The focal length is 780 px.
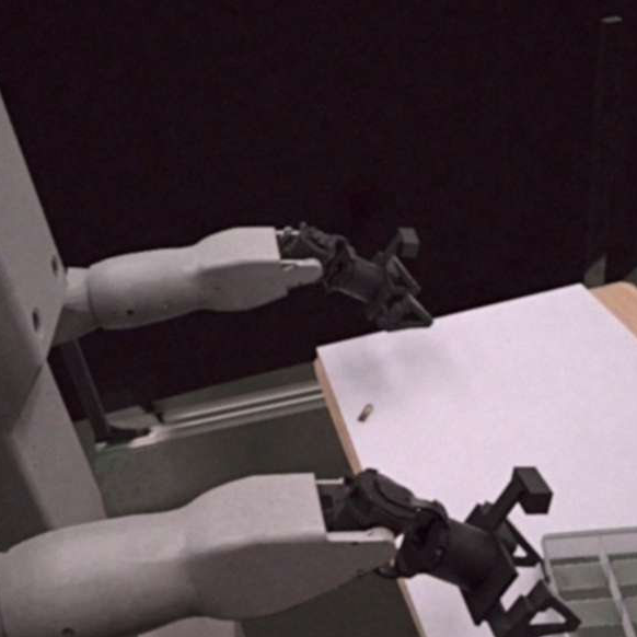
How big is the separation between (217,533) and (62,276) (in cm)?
40.6

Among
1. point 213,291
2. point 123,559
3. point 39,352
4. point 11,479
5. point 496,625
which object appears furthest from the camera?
point 213,291

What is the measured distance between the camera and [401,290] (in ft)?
4.208

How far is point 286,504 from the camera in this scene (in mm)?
680

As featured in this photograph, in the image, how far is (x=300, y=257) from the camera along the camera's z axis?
3.731 feet

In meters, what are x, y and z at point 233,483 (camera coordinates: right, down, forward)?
(-0.078, 0.151, 0.714)

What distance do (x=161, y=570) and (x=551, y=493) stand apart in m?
0.346

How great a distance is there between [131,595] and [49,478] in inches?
12.35

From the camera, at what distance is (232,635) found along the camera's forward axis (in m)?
1.375

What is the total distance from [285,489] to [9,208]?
38.7 cm

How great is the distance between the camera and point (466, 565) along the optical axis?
706mm

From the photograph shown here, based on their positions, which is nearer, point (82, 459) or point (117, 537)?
point (117, 537)

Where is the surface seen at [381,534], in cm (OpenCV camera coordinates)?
(5.3, 18.4, 66.2)

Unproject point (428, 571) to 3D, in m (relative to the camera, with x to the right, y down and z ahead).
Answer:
(0.099, 0.228, 0.701)

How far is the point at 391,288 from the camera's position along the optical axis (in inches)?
45.61

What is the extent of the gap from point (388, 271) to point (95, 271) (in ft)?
1.422

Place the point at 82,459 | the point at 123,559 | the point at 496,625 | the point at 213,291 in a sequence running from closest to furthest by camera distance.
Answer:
the point at 123,559, the point at 496,625, the point at 82,459, the point at 213,291

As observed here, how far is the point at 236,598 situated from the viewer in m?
0.663

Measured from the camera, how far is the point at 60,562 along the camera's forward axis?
0.653 meters

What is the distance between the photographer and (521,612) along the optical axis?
689 mm

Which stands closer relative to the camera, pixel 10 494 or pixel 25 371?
pixel 25 371

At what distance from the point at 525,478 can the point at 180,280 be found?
59.3 centimetres

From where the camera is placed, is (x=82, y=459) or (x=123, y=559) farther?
(x=82, y=459)
